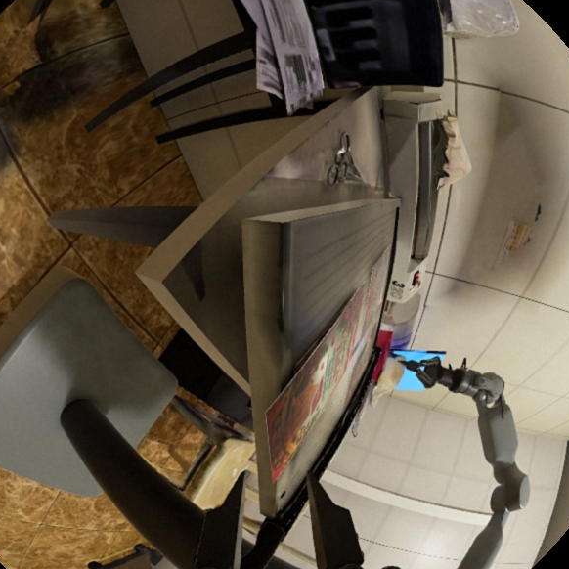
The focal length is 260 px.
**how far ahead of the gripper tips is the spot at column 393, row 67 along its axis
Measure in cm.**
14.2

**If you want to line up with the spot at column 173, row 539, is it a left or a right move?**
left

**What's the forward offset of the spot at column 349, row 319 from the fingertips along the tool axis? Measure in cm.**
11.3

**Determine whether the gripper is lined up with the spot at column 349, row 319 to a tolerance of 3cm. Return a boolean.**
False

